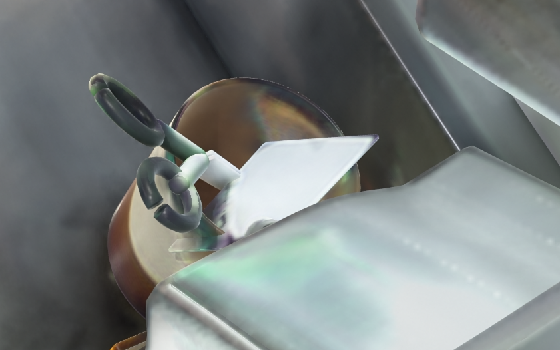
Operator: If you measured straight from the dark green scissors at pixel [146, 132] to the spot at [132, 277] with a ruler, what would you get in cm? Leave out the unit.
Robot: 9.4
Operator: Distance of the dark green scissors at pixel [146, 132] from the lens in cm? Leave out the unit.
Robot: 56.3
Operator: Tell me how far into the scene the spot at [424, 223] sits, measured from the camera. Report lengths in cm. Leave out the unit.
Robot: 49.8
